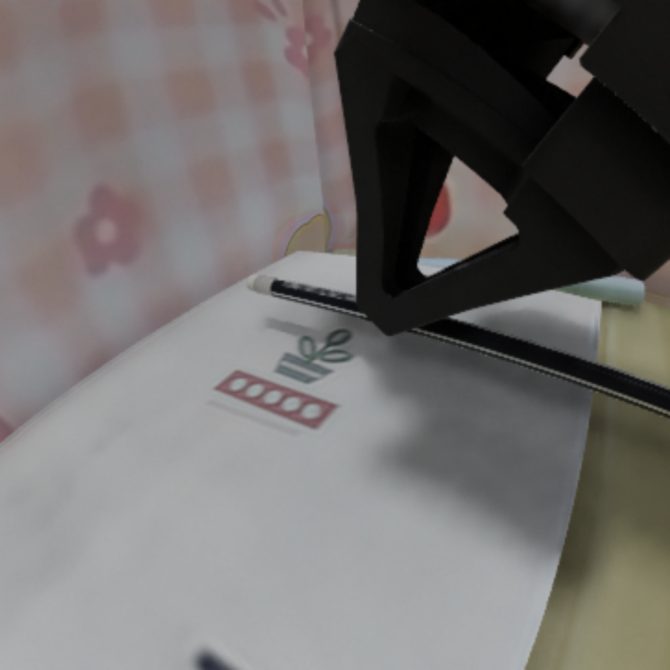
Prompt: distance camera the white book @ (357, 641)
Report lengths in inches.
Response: It's about 2.3 inches away.

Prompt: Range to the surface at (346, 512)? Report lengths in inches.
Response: Close to 3.4 inches.

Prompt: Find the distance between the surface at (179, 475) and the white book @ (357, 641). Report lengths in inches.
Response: Straight line: 2.5 inches.

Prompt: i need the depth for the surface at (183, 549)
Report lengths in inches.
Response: 3.2 inches from the camera.

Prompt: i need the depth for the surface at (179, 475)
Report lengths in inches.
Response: 4.0 inches.

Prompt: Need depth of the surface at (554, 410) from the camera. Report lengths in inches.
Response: Approximately 4.2 inches.

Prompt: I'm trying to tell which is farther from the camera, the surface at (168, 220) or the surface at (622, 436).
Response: The surface at (168, 220) is more distant.

